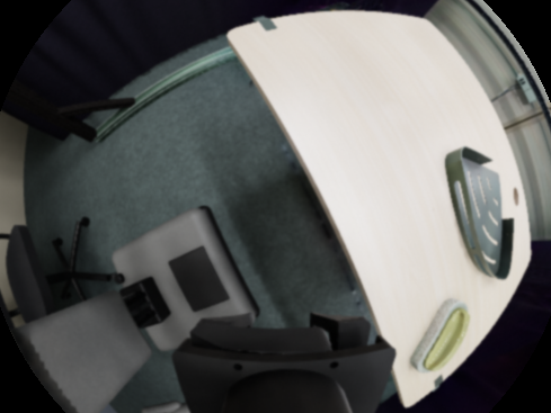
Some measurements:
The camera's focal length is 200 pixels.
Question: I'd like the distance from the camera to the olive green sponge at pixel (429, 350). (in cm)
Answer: 18.8 cm.

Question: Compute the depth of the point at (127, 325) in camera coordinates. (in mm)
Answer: 280 mm.

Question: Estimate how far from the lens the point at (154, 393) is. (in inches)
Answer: 28.8 in.

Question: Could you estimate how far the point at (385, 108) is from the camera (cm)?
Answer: 23.9 cm.

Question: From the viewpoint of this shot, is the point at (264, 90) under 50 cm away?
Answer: Yes.

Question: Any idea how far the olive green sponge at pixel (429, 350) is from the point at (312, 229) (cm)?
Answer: 68.5 cm.

